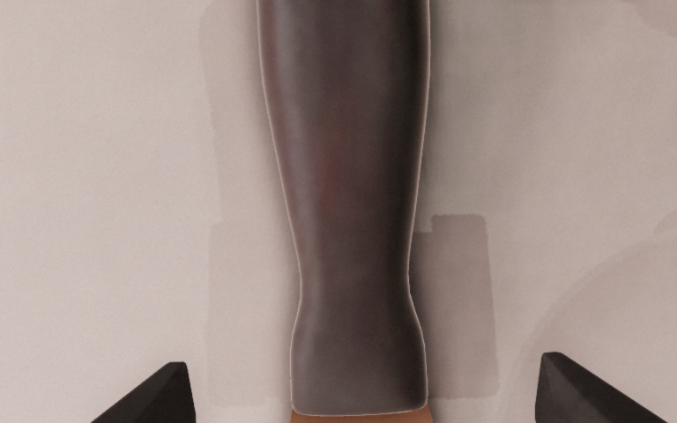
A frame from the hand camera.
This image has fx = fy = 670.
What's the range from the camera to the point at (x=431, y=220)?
Approximately 14.3 cm.
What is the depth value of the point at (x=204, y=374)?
14.8 cm.
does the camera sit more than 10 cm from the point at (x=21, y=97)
yes
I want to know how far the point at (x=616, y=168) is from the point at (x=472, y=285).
About 3.9 cm apart.
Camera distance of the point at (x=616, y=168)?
Its depth is about 14.2 cm.
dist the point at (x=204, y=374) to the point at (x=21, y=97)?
Straight line: 7.1 cm.
